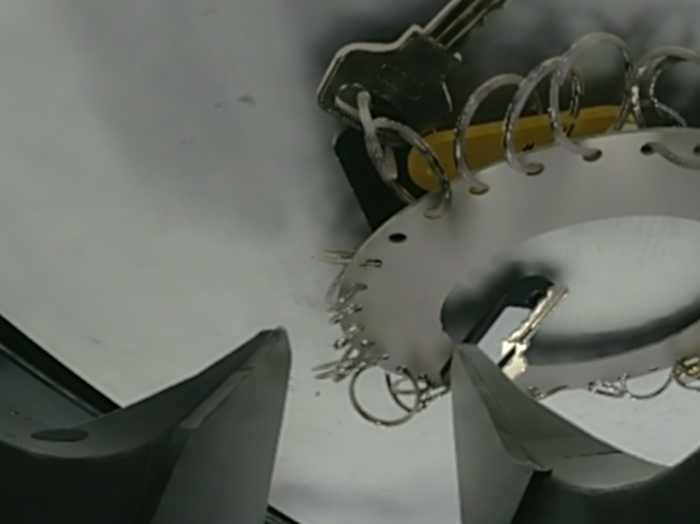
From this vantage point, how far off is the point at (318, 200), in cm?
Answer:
15.6 cm
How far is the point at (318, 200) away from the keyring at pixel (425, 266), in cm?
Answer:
3.2 cm
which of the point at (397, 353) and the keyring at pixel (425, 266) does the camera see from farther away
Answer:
the point at (397, 353)
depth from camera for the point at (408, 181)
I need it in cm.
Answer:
14.0 cm
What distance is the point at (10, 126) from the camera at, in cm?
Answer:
13.9 cm
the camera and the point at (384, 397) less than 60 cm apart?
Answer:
yes
